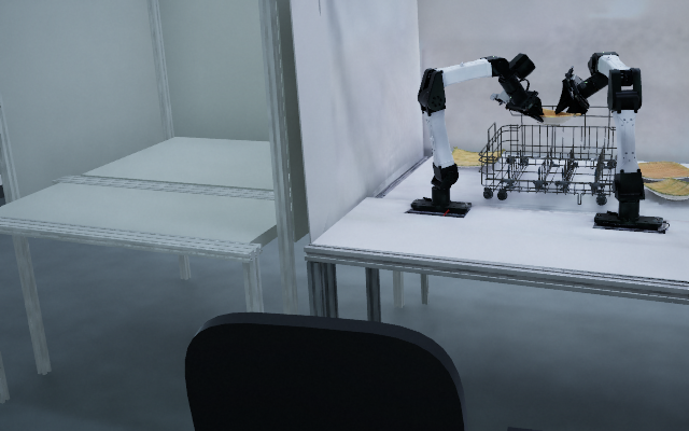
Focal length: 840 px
From this vantage point, how far off is the orange leaf shaped plate at (x=557, y=119)?
9.3 feet
Range to the wire dish rack at (x=504, y=195)?
9.5 feet
Of the spot at pixel (x=479, y=1) and the spot at pixel (x=328, y=50), which one is farther from the camera?
the spot at pixel (x=479, y=1)
Estimate the distance from the camera to the yellow woven plate at (x=668, y=185).
9.6 feet
